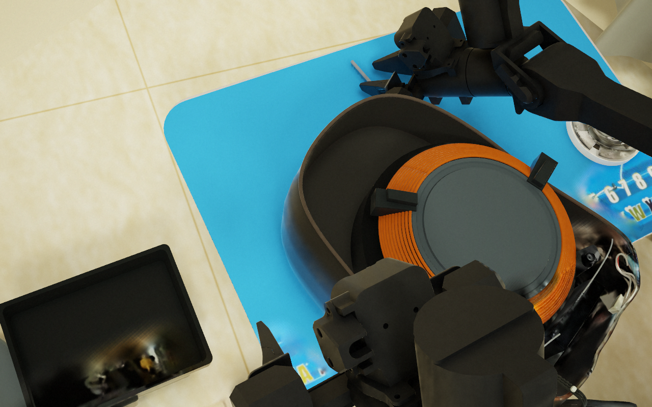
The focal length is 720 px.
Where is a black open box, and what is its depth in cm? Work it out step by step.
Position in the image: (138, 352)
Endpoints: (16, 373), (193, 308)
Size in the image = sqrt((193 - 16)^2 + (373 - 308)^2) = 189 px
Actual size ≈ 22.1 cm
Depth = focal length * actual size / size in the image = 720 * 22.1 / 189 = 84.2 cm
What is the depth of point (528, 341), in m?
0.308
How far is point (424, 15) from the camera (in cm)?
81.3
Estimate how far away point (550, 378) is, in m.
0.292
